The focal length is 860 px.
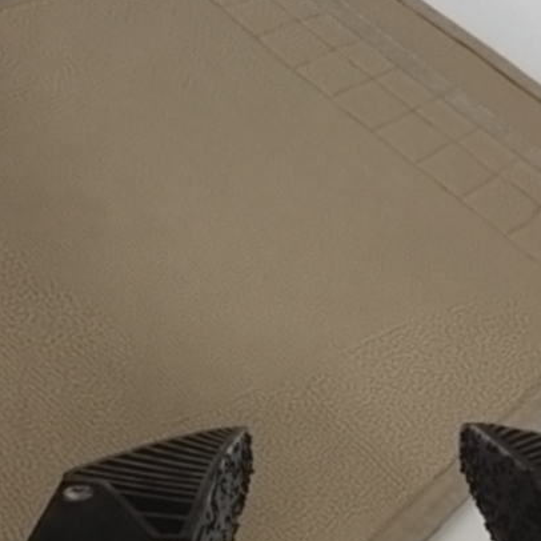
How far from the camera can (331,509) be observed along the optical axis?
29.6 cm

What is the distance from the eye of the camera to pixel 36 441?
0.951 ft

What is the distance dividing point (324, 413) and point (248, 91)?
0.190m

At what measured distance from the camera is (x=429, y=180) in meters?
0.425

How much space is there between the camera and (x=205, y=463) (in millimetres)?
158

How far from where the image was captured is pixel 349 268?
1.227ft

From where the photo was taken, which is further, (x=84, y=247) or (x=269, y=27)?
(x=269, y=27)

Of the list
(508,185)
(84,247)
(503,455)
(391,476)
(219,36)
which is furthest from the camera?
(219,36)

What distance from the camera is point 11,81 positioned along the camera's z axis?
0.408 m

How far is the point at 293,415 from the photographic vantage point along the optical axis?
12.56 inches

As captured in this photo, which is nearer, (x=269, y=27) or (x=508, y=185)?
(x=508, y=185)

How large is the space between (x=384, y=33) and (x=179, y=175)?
0.590 ft

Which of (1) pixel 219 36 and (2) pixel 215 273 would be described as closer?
(2) pixel 215 273

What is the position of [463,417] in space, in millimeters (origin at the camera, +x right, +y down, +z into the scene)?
(75, 57, 333)

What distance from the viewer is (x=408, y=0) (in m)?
0.537

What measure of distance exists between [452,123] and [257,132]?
0.111 metres

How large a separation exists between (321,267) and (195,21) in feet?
0.581

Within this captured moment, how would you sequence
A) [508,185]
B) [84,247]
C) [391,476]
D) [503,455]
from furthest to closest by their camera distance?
[508,185]
[84,247]
[391,476]
[503,455]

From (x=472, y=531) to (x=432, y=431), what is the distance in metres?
0.039

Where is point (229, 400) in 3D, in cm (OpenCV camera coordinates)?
(-1.5, 4.8, 31.8)

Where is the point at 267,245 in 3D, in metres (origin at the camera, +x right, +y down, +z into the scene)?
(-0.001, -0.011, 0.373)

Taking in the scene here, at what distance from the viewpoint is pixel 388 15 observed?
521 millimetres

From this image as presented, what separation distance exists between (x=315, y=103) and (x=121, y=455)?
0.311 metres
